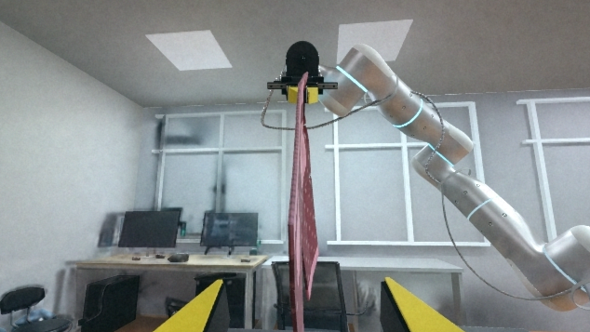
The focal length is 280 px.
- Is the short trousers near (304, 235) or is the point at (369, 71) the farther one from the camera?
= point at (369, 71)
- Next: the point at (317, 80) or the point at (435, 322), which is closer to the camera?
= point at (435, 322)
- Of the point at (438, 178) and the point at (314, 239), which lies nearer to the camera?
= point at (314, 239)
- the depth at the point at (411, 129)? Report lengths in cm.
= 77.6
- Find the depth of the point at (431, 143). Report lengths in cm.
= 81.8
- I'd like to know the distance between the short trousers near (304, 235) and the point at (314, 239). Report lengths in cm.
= 8.7
